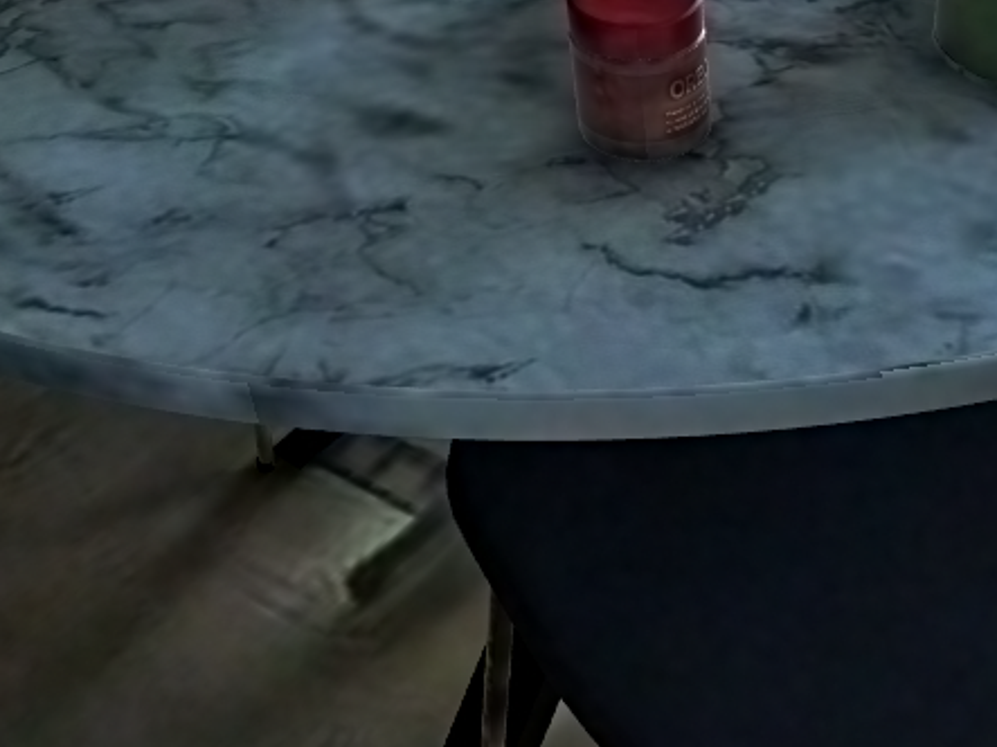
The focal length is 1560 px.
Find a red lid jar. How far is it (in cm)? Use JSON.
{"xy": [656, 127], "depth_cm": 50.8}
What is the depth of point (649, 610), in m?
0.737
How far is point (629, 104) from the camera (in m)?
0.502
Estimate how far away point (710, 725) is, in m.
0.694
